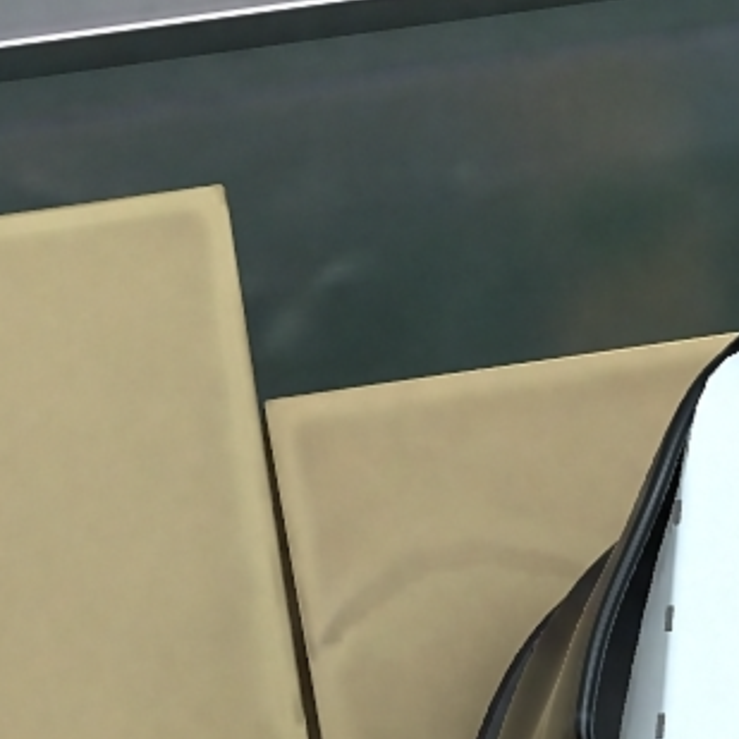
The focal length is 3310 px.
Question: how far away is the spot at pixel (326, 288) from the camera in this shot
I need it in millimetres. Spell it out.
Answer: Seven hundred seven millimetres

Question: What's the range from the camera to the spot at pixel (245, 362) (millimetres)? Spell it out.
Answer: Five hundred sixty-one millimetres

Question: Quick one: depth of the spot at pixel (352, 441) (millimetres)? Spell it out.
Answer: Five hundred fifty-nine millimetres

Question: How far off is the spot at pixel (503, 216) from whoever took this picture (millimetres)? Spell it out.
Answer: Seven hundred fifteen millimetres

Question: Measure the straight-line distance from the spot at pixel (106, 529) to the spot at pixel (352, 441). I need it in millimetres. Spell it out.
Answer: Forty-four millimetres

